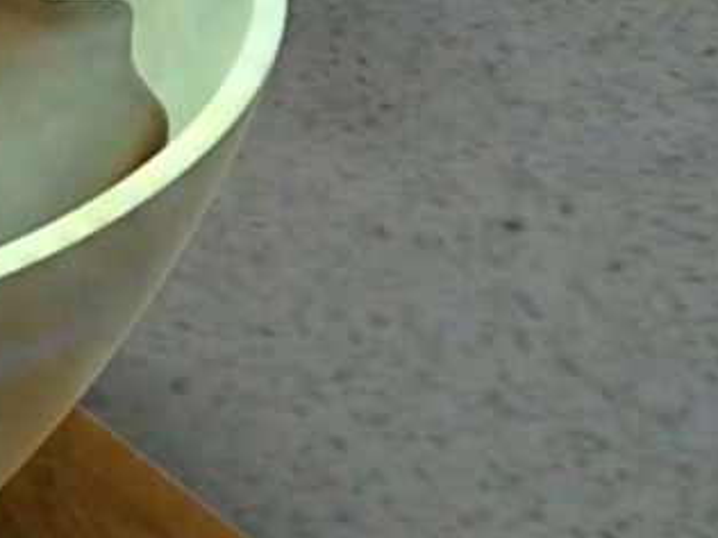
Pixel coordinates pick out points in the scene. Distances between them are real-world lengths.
Please estimate how far pixel (405, 300) lies from pixel (26, 191).
Answer:
16.7 cm
Checking: how far is pixel (142, 239) from my camera right now?
Answer:
15.6 cm
If you measured straight from pixel (612, 359) to pixel (142, 239) with a ruler, what would you get?
Answer:
18.2 cm
how far is it pixel (44, 169) to pixel (612, 57)
Answer:
26.1 cm
